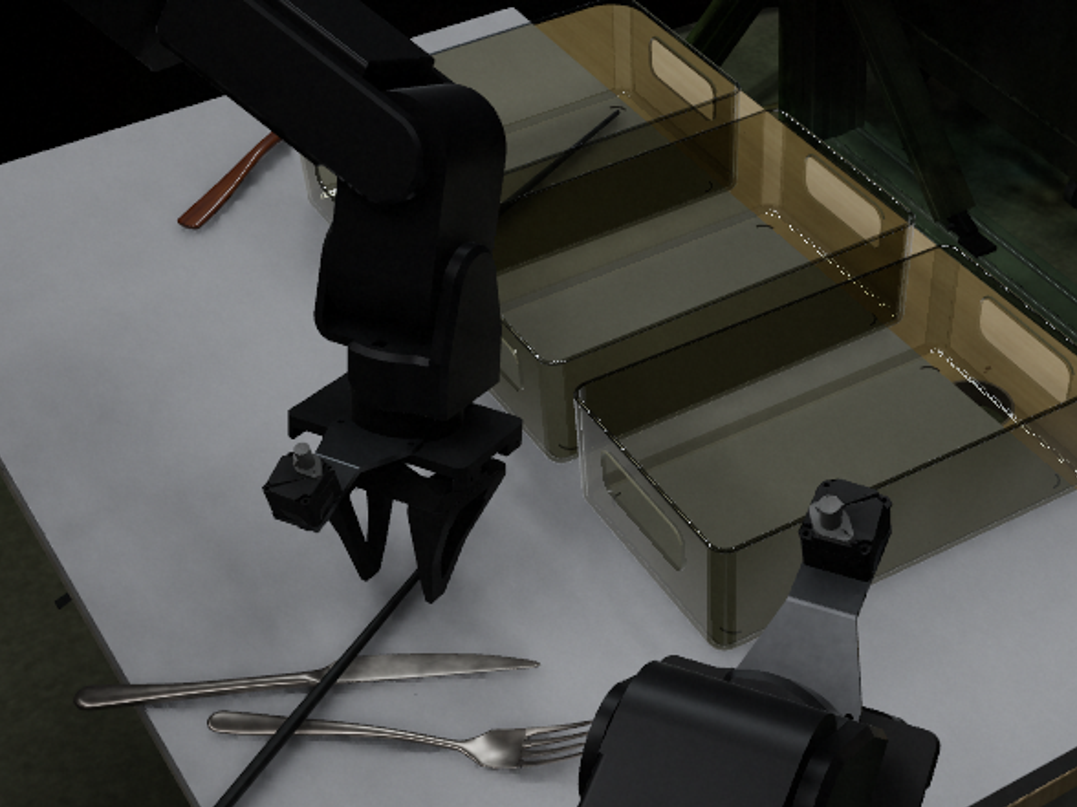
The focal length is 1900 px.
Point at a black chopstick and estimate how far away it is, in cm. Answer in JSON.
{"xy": [233, 791], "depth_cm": 90.7}
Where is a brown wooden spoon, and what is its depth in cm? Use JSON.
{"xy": [200, 215], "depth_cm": 125.5}
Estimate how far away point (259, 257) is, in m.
1.232
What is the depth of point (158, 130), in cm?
133.7
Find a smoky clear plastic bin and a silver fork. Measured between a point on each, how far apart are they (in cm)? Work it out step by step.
Smoky clear plastic bin: at (740, 434), depth ≈ 110.3 cm
Silver fork: at (510, 749), depth ≈ 93.7 cm
Gap in the image plane ≈ 20.5 cm
Depth gap = 110.3 − 93.7 = 16.6 cm
Distance = √(gap in the image plane² + depth gap²) = √(20.5² + 16.6²) = 26.4 cm
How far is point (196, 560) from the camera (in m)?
1.035
